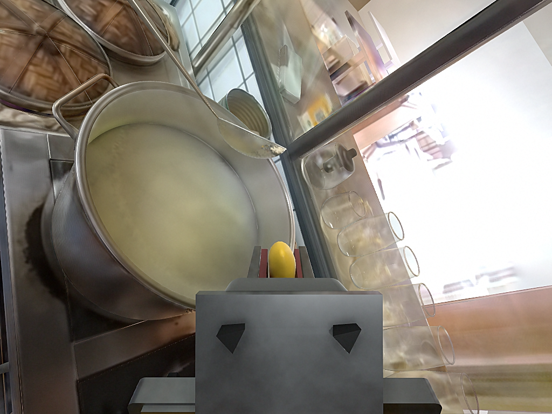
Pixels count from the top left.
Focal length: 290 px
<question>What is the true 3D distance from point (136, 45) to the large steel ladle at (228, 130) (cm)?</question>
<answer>60.2</answer>
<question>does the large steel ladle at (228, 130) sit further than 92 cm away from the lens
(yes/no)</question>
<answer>no</answer>
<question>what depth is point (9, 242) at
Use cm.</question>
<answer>41.5</answer>
